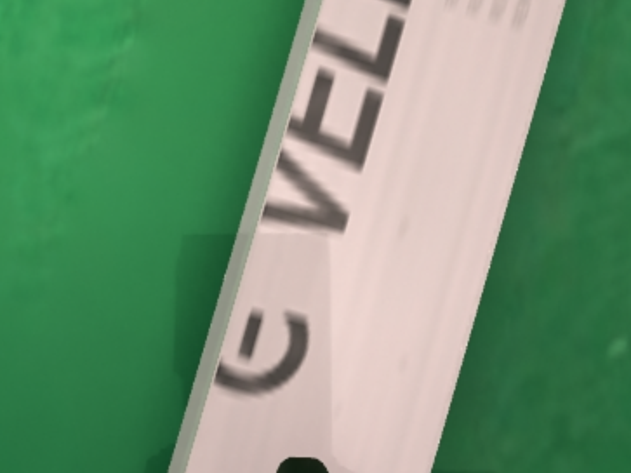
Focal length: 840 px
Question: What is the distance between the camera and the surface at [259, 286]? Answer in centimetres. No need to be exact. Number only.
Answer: 13

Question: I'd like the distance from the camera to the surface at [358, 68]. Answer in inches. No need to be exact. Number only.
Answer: 5

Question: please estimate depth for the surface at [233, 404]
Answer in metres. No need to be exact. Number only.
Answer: 0.13

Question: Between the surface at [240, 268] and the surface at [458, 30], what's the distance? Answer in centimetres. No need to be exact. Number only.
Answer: 5

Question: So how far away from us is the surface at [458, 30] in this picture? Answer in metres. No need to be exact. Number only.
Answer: 0.13

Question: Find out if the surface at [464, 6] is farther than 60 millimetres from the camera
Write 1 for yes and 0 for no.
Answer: 1

